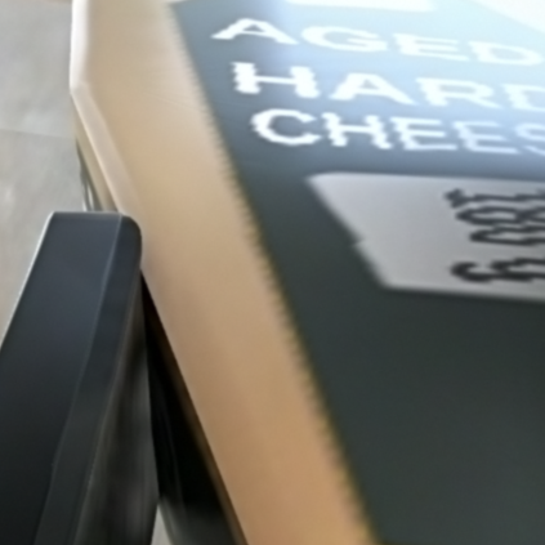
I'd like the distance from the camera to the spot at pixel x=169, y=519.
Estimated at 8.3 centimetres.

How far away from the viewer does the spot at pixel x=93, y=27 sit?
Roughly 10.6 centimetres from the viewpoint.

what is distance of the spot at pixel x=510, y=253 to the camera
That's 7.4 centimetres.

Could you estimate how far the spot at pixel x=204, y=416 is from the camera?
Around 6.3 centimetres.

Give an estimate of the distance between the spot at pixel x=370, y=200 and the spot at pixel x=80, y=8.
It's about 4.5 centimetres.

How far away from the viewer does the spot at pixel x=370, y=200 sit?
Around 8.0 centimetres.

